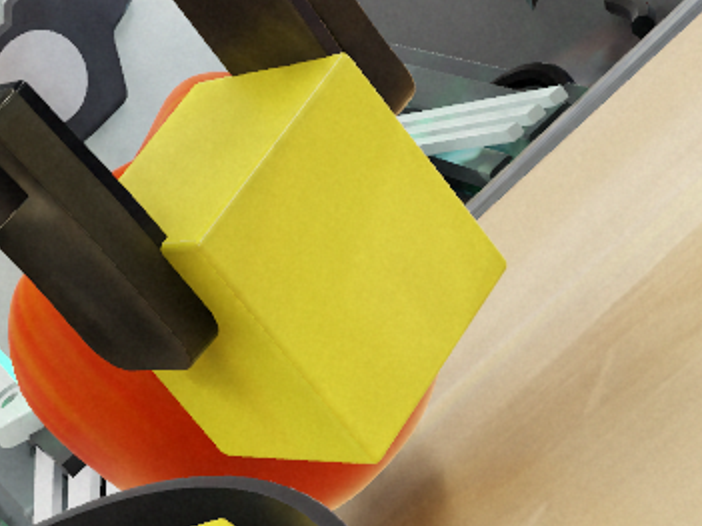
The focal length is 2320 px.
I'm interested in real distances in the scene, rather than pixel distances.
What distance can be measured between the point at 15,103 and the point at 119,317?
0.029 m

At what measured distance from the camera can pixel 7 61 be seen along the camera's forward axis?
0.794 m

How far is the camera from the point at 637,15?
92.2 centimetres

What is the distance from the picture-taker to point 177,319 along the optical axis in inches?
9.87

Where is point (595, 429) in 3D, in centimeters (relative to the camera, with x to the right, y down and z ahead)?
(4.4, 3.0, 42.3)

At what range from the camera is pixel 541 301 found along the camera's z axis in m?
0.474

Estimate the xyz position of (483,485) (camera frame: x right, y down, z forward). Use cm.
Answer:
(2.4, 4.1, 43.2)

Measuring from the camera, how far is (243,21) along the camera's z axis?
0.271m

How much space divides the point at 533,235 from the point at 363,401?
9.75 inches

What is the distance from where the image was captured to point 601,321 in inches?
17.82

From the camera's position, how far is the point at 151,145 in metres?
0.281

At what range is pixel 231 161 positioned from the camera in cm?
25.7
